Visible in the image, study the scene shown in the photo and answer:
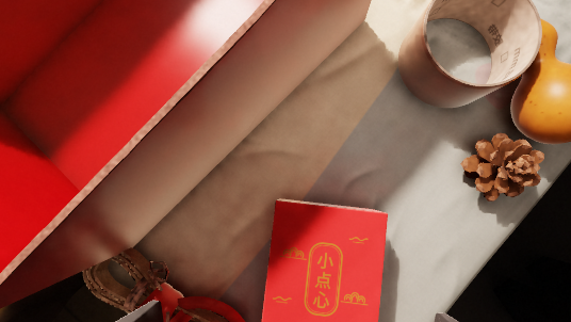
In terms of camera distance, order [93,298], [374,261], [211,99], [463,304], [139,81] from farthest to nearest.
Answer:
[93,298] → [463,304] → [139,81] → [374,261] → [211,99]

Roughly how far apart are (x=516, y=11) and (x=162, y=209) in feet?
0.962

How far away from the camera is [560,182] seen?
69.6cm

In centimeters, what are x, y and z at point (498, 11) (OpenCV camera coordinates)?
(15.8, -11.1, 22.1)

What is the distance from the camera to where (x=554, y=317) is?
0.520 meters

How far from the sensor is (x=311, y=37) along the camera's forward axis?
7.54 inches

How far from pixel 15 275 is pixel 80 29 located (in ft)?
0.731

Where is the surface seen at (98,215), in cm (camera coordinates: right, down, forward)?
(-9.0, 2.7, 13.9)

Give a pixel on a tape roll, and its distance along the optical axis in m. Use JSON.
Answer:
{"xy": [495, 7], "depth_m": 0.221}

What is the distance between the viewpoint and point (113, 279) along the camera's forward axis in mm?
232

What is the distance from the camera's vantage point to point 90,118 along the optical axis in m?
0.249

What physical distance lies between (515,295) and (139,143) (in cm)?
80.5

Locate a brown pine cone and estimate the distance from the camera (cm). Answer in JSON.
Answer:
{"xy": [503, 165], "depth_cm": 21.1}

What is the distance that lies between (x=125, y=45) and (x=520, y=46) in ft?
1.016

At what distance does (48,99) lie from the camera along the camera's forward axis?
252 mm

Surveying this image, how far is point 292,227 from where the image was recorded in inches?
7.77

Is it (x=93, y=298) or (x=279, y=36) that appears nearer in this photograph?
(x=279, y=36)

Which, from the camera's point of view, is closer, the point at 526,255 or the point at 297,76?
the point at 297,76

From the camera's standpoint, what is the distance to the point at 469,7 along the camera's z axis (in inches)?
9.15
